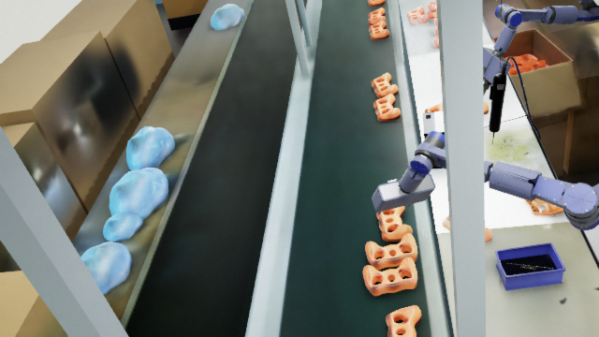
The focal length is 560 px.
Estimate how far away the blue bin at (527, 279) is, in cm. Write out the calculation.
Actual size ≈ 10.7 cm
Opposite edges: (527, 245), (533, 287)
Apparent size = √((533 - 527)² + (287 - 245)²) = 42 px
Distance = focal length × actual size / apparent size = 560 × 10.7 / 42 = 142.7 cm
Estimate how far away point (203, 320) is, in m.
1.537
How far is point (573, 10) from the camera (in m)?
1.996
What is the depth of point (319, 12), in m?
3.143
